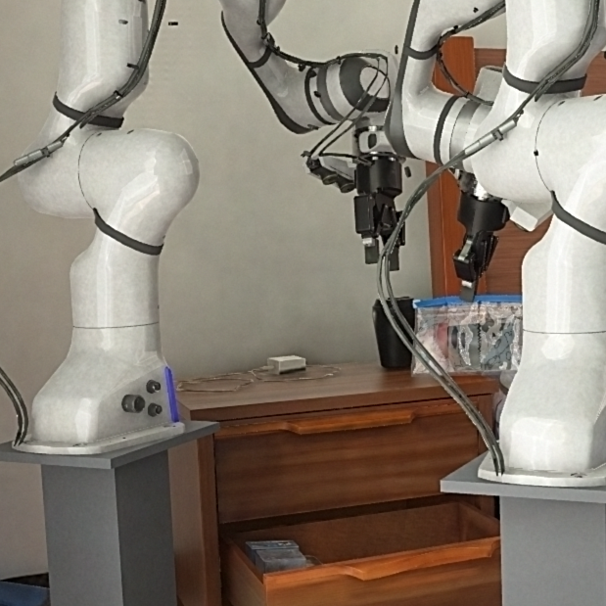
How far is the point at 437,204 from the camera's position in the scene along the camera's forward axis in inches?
87.35

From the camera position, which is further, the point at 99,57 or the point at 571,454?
the point at 99,57

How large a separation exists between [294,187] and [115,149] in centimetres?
83.7

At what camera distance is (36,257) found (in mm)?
2133

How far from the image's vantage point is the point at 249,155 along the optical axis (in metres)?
2.233

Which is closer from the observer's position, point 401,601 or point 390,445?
point 401,601

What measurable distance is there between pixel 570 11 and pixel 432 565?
0.834 metres

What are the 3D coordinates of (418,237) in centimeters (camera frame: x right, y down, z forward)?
(23.5, -13.3, 234.5)

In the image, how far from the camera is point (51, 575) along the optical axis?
150.3cm

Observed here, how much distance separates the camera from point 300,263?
2276mm

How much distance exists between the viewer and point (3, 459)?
4.725ft

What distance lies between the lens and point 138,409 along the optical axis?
4.790 ft

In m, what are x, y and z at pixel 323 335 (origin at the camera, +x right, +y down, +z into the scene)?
(0.042, 0.064, 2.299)

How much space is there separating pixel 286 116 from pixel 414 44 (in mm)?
392

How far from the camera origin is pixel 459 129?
1.531m

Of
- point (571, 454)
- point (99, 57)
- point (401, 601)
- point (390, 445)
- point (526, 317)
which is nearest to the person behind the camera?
point (571, 454)

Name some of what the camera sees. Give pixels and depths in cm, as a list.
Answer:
- nightstand drawer (285, 454): 189.9 cm

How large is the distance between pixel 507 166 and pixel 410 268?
3.625 ft
